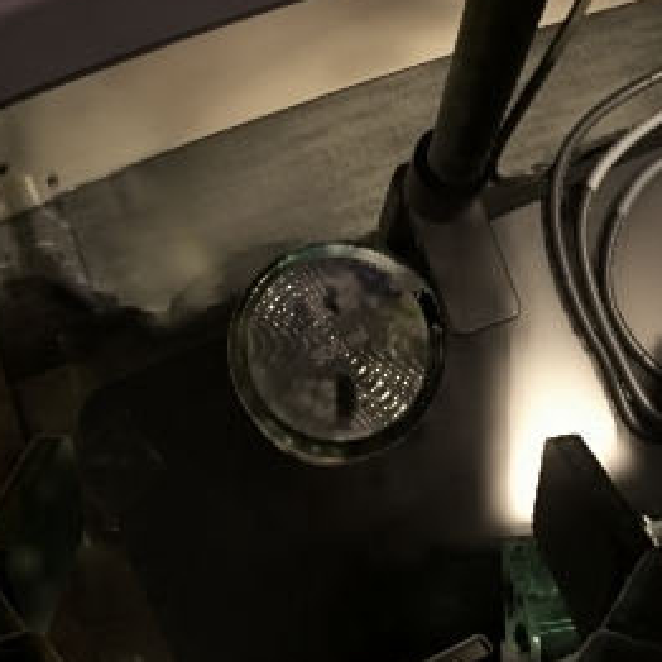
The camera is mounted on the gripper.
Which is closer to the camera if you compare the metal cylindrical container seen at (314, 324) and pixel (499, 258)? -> The metal cylindrical container seen at (314, 324), by the look of it.
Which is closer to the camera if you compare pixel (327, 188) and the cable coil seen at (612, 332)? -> The cable coil seen at (612, 332), by the look of it.
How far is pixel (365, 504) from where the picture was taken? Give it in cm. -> That's 26 centimeters.
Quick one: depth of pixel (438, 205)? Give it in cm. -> It's roughly 26 centimeters from the lens.
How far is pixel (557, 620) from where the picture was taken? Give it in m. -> It's 0.22 meters away.
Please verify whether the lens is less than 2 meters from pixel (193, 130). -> yes
